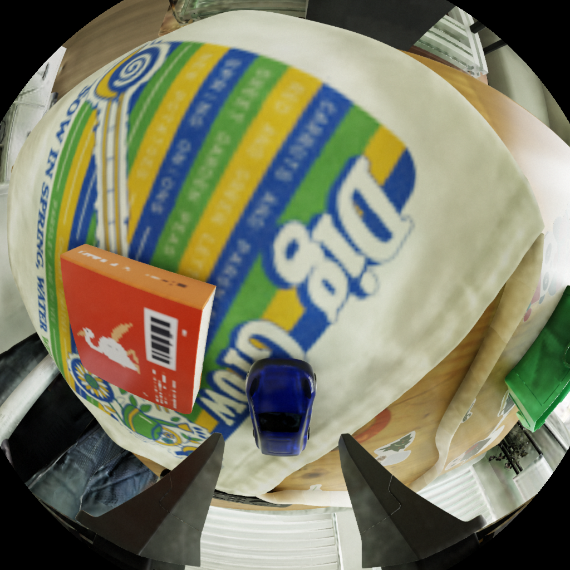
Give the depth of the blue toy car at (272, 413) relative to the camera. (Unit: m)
The depth is 0.094 meters.

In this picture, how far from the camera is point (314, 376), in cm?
Looks like 9.7 centimeters.

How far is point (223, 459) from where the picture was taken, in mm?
I'd say 142 millimeters.

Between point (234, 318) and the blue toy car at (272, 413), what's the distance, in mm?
~49 millimeters

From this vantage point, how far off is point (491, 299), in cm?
Maybe 7.9 centimeters.

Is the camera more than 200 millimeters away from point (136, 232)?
no

